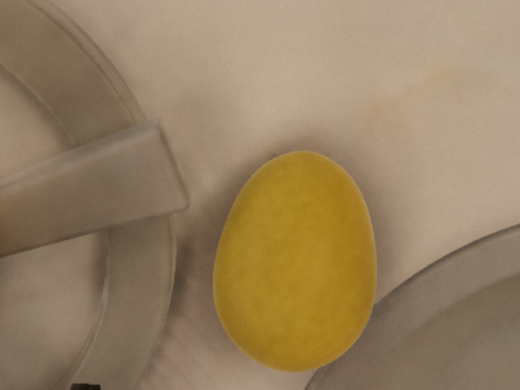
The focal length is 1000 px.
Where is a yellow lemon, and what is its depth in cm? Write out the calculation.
Pixel: (283, 226)
Opposite edges: (294, 151), (294, 371)
Size in the image = 371 - 151 = 220 px
Physical size ~ 4.3 cm
Depth = focal length * physical size / size in the image = 1000 * 4.3 / 220 = 19.5 cm
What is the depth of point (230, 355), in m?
0.228
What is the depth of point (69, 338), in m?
0.223
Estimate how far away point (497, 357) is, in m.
0.296
